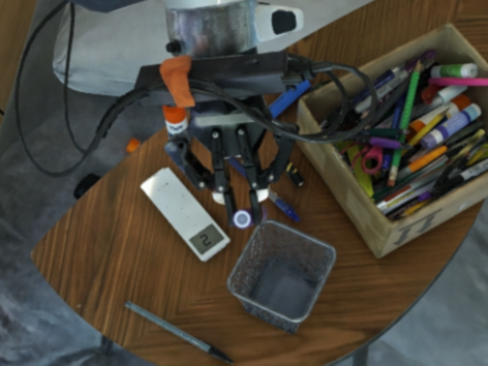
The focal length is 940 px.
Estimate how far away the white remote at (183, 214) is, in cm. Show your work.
Actual span ≈ 4.3 cm
Edge pixels: (171, 225), (198, 202)
Span in pixels = √((198 − 171)² + (225 − 202)²) = 35 px
Depth = focal length × actual span ÷ span in pixels = 940 × 4.3 ÷ 35 = 115.5 cm
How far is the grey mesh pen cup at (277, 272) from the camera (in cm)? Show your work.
Actual span ≈ 9.8 cm
Edge pixels: (240, 254), (319, 293)
Span in pixels = √((319 − 240)² + (293 − 254)²) = 88 px
Depth = focal length × actual span ÷ span in pixels = 940 × 9.8 ÷ 88 = 104.7 cm
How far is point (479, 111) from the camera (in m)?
1.234
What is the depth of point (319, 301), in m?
1.145
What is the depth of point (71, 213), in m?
1.185
